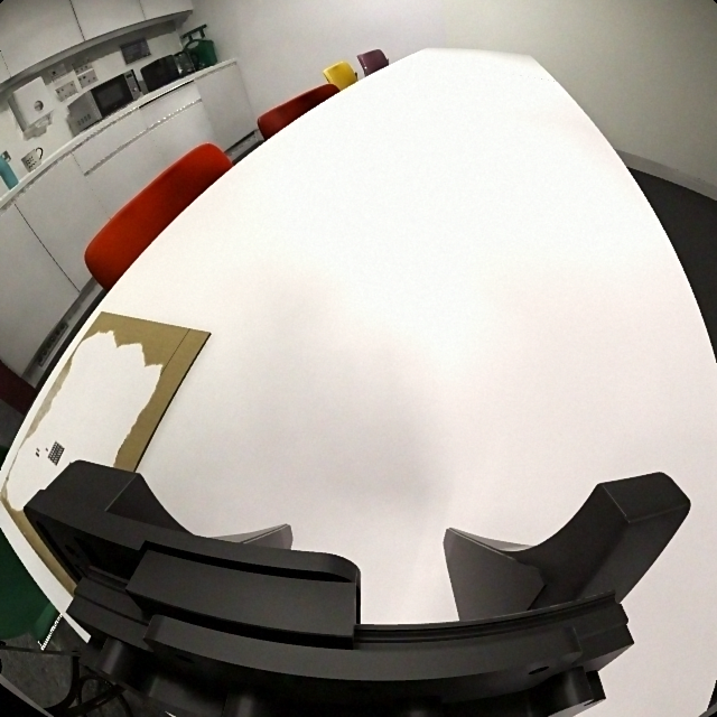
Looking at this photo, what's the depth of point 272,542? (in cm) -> around 12 cm
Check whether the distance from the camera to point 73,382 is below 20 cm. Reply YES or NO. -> NO
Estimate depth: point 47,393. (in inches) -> around 12 in
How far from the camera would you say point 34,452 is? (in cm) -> around 26 cm
